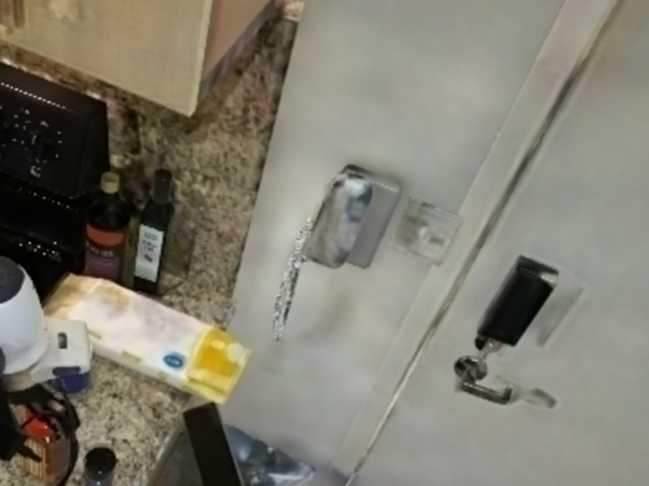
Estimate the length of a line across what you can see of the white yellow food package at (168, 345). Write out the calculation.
Physical size: about 35.2 cm
Edges: (52, 295), (238, 376)
Size in the image = sqrt((238 - 52)^2 + (376 - 295)^2) = 203 px
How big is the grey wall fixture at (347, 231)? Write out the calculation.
Physical size: about 18.0 cm
Edges: (333, 268), (372, 172)
Size in the image = sqrt((372 - 333)^2 + (268 - 172)^2) = 104 px
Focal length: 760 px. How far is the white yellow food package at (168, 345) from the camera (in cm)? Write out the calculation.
Depth = focal length * physical size / size in the image = 760 * 35.2 / 203 = 131.8 cm
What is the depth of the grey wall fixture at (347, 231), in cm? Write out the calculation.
Depth = focal length * physical size / size in the image = 760 * 18.0 / 104 = 131.5 cm
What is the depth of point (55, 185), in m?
1.263
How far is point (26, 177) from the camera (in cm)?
126.5
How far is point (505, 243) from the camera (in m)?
1.248
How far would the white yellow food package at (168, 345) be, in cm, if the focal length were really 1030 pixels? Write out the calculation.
Depth = focal length * physical size / size in the image = 1030 * 35.2 / 203 = 178.6 cm
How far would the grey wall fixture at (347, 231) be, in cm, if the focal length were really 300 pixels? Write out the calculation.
Depth = focal length * physical size / size in the image = 300 * 18.0 / 104 = 51.9 cm
